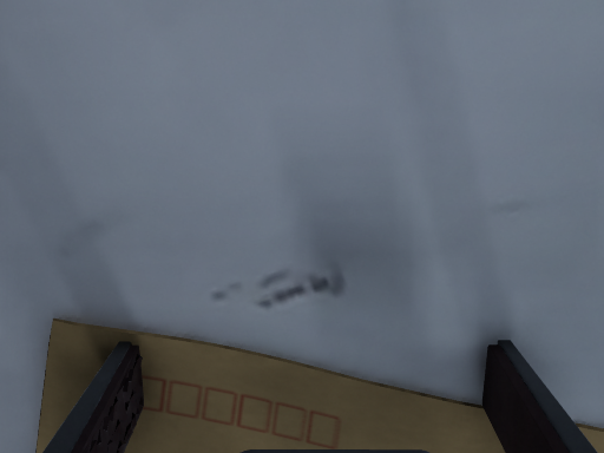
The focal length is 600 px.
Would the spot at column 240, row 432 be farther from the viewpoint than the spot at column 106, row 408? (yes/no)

Yes

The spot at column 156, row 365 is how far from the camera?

Approximately 16.7 cm.

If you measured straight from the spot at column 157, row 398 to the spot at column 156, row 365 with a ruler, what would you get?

roughly 1.0 cm

